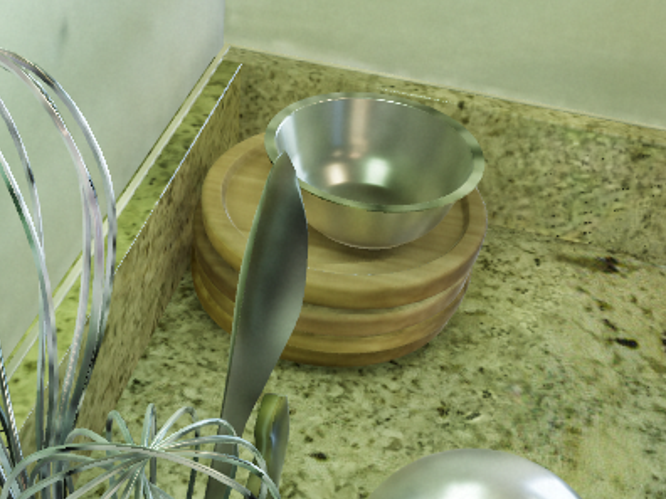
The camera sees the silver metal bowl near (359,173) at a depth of 750 mm.
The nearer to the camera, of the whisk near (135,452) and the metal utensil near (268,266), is the whisk.
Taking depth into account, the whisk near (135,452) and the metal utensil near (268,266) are 139 mm apart.
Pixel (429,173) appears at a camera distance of 736 mm.
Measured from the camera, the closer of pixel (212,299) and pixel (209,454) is pixel (209,454).
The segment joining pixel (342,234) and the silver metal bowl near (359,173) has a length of 93 mm.
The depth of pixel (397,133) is 744 mm.
